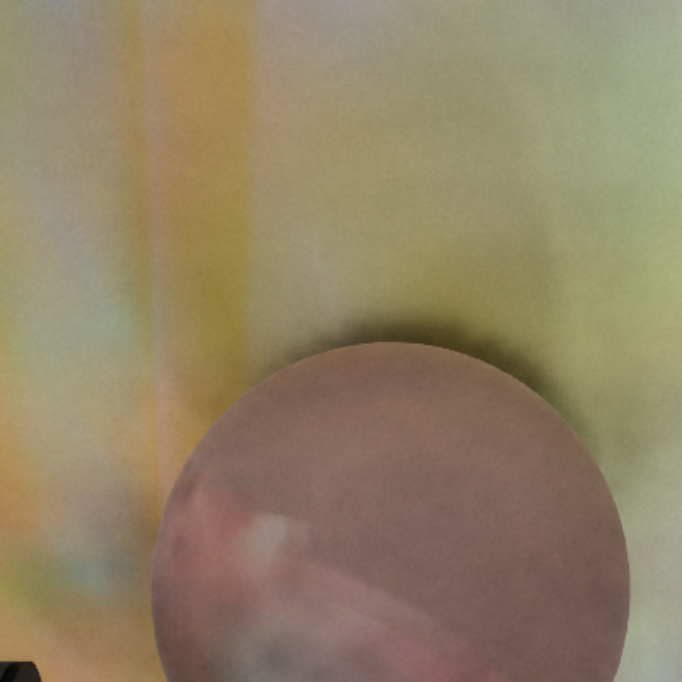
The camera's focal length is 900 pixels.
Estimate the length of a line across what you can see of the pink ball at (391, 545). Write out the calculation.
Actual size ≈ 5.6 cm
Edges: (155, 545), (625, 545)
Apparent size = 625 − 155 = 470 px
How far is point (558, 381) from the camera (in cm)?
14.3
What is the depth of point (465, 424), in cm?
10.3
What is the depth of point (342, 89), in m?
0.116
